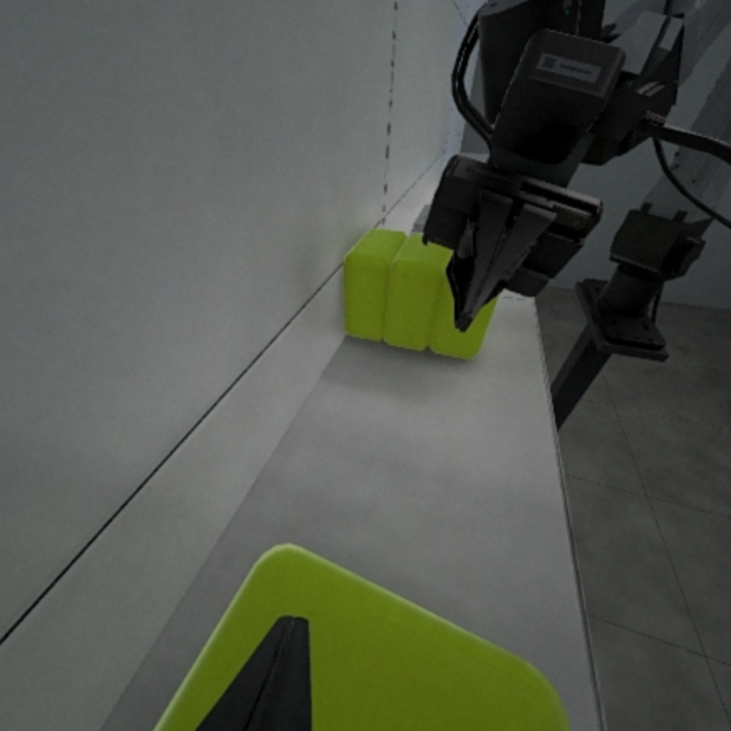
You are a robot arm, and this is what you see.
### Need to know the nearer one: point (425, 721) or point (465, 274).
point (425, 721)

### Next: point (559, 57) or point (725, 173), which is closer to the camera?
point (559, 57)

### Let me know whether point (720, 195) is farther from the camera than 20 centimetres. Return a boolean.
true

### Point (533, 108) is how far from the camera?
15.8 centimetres

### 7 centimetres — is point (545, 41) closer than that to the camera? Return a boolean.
false

